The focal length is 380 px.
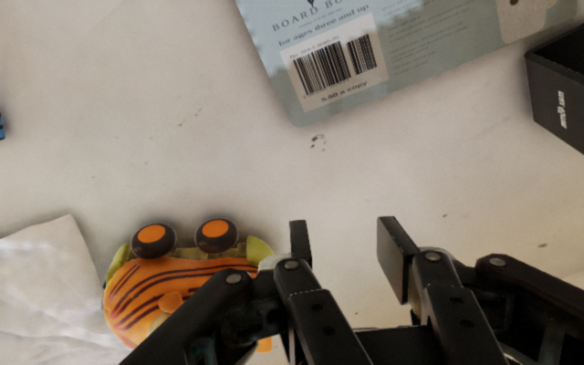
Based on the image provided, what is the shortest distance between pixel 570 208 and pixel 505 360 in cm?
27.7

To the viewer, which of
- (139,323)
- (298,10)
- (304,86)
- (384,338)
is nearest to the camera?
(384,338)

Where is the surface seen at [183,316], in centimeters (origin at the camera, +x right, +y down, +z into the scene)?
(-2.8, 3.5, 9.9)

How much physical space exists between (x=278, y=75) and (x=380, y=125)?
76 millimetres

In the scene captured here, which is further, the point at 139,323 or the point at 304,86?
the point at 139,323

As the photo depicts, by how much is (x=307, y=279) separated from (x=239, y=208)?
0.155m

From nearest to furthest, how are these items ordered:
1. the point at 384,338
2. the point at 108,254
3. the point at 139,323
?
1. the point at 384,338
2. the point at 139,323
3. the point at 108,254

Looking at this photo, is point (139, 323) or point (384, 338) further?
point (139, 323)

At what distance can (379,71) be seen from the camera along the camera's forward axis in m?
0.202

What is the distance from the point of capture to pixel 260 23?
0.606ft

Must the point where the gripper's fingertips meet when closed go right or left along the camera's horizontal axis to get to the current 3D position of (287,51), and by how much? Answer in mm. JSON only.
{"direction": "left", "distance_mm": 24}

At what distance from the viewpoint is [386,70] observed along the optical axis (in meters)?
0.202

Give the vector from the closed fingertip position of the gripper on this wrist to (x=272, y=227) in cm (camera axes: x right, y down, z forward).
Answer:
(-3.7, 0.8, 10.6)

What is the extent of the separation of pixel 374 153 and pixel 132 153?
15.4cm

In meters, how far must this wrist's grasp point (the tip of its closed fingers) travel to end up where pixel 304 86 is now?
0.085

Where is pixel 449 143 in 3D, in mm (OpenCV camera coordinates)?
(104, -26, 250)

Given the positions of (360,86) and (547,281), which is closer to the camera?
(547,281)

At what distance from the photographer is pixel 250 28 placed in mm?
186

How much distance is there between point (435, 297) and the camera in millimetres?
97

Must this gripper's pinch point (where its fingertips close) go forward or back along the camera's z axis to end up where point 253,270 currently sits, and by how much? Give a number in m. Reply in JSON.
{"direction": "forward", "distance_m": 0.078}

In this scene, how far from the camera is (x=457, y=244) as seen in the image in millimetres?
303

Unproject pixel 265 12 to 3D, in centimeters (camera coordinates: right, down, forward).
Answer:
(-1.3, -8.2, 18.2)

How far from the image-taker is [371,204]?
10.73 inches

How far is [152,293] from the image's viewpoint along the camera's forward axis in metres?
0.229

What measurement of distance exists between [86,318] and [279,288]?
0.225 metres

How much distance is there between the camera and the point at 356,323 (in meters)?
0.349
